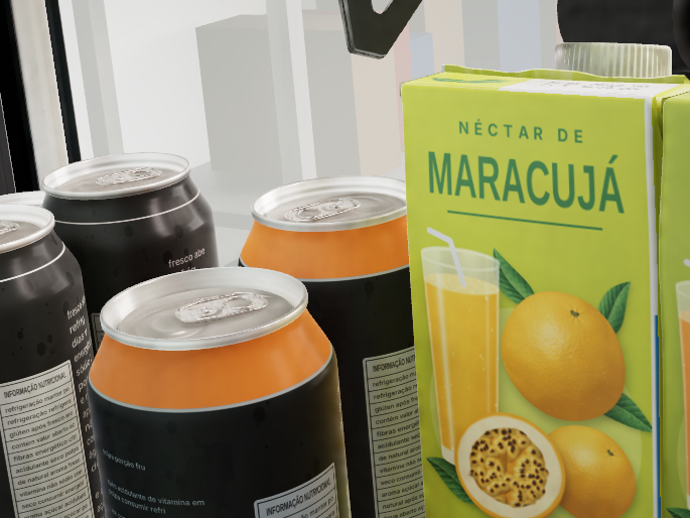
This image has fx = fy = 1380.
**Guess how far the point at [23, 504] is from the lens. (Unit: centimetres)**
The point at [23, 504] lies at roughly 43.6 cm from the camera.

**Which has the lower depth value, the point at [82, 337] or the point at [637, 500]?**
Between the point at [82, 337] and the point at [637, 500], the lens is nearest to the point at [637, 500].

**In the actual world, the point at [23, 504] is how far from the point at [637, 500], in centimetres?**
distance from the point at [23, 504] to the point at [637, 500] is roughly 19.3 cm

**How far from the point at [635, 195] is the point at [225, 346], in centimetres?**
Taking depth into account, the point at [225, 346] and the point at [635, 195] are 10.6 cm apart.

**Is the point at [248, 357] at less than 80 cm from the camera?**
Yes

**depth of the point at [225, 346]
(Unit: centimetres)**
The point at [225, 346] lies at roughly 33.2 cm from the camera.

